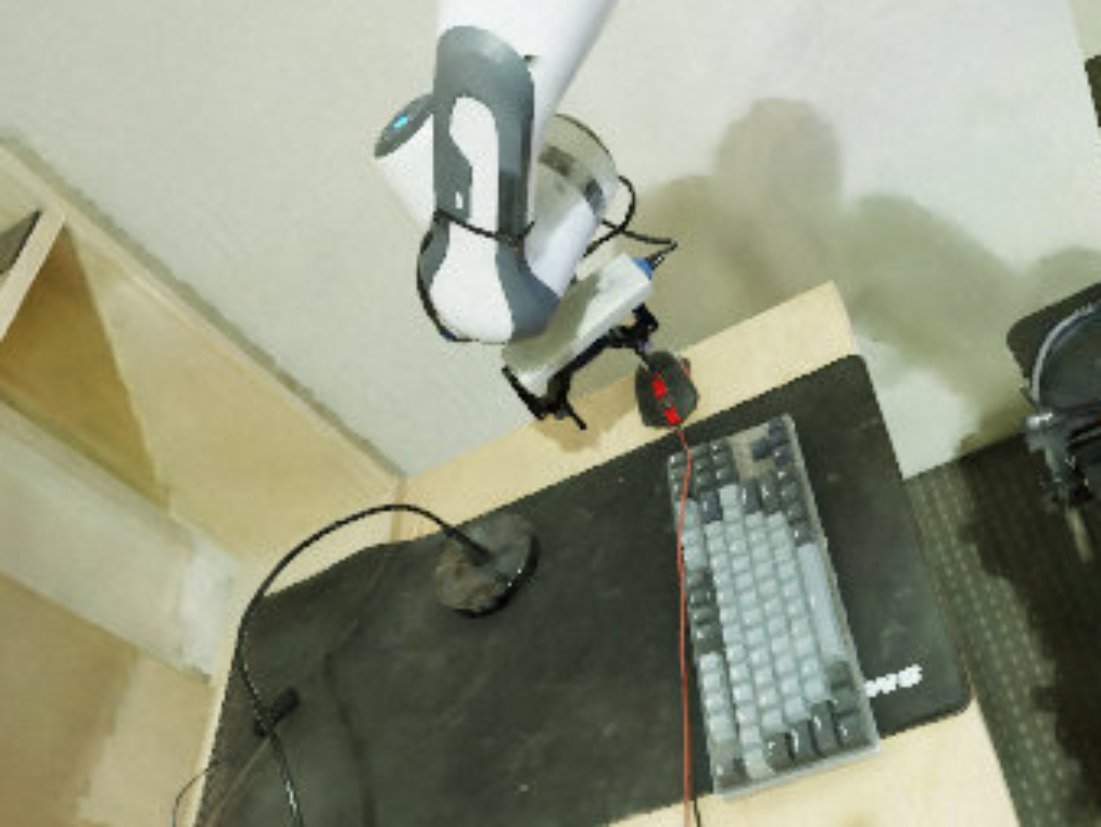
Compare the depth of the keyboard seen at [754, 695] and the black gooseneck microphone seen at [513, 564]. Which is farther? black gooseneck microphone
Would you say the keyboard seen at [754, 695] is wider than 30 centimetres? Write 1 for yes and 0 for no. 0
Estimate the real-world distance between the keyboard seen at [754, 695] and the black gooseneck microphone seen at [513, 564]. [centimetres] 34.1
